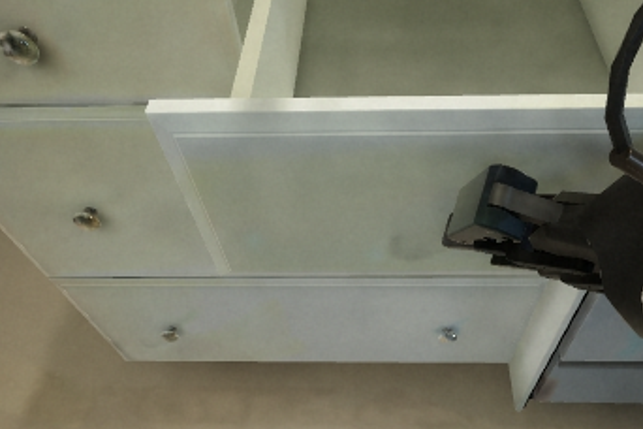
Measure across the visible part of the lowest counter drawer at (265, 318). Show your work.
Real span ≈ 73.7 cm
Endpoints: (86, 318), (529, 318)
Span in pixels = 529 - 86 = 443 px
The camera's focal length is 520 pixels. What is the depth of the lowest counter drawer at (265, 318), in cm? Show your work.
Distance = focal length · real span / span in pixels = 520 · 73.7 / 443 = 86.5 cm
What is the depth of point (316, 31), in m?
0.522
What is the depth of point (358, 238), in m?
0.351
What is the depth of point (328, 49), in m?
0.503
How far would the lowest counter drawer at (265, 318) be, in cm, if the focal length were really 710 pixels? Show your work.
Distance = focal length · real span / span in pixels = 710 · 73.7 / 443 = 118.1 cm
